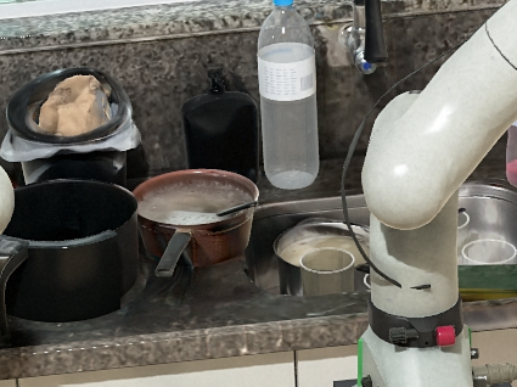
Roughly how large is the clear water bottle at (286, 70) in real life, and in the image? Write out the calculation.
True size ≈ 29.9 cm
Edge pixels: (284, 5), (291, 188)
Apparent size = √((291 − 284)² + (188 − 5)²) = 183 px
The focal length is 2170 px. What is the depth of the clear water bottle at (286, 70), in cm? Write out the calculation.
Distance from the camera = focal length × true size ÷ apparent size = 2170 × 29.9 ÷ 183 = 354.6 cm
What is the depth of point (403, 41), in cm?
347.4
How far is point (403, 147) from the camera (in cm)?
258.2
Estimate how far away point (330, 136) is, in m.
3.53
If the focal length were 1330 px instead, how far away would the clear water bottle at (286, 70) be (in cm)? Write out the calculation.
Distance from the camera = focal length × true size ÷ apparent size = 1330 × 29.9 ÷ 183 = 217.3 cm
